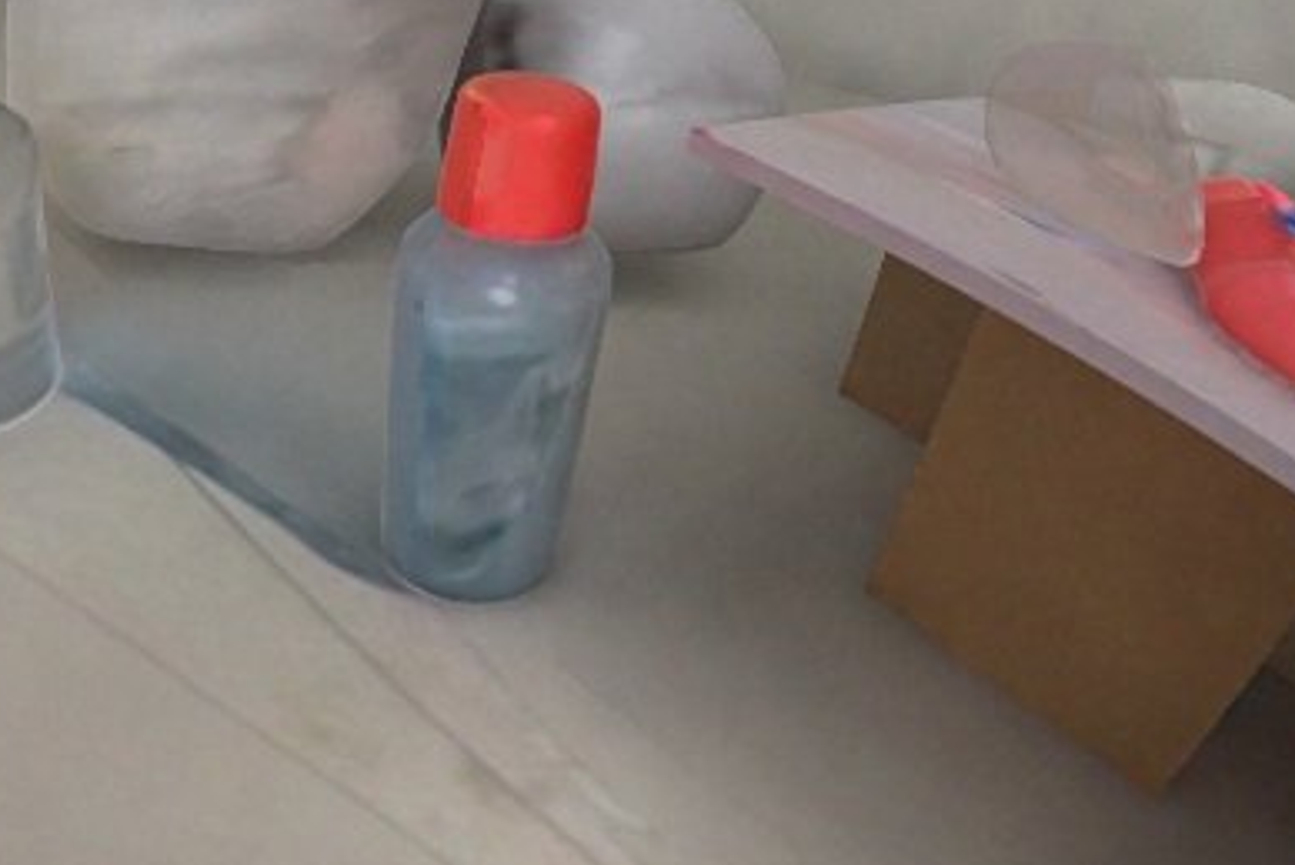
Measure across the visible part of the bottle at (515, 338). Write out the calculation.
Physical size ≈ 14.9 cm
Edge pixels: (390, 328), (600, 346)
Size in pixels = sqrt((600 - 390)^2 + (346 - 328)^2) = 211 px
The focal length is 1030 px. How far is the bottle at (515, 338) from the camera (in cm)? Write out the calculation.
Distance = focal length * physical size / size in pixels = 1030 * 14.9 / 211 = 72.7 cm
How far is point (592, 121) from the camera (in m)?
0.62
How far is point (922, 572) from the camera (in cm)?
88.0
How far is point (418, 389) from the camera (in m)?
0.70
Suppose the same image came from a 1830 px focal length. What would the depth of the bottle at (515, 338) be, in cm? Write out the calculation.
Distance = focal length * physical size / size in pixels = 1830 * 14.9 / 211 = 129.2 cm
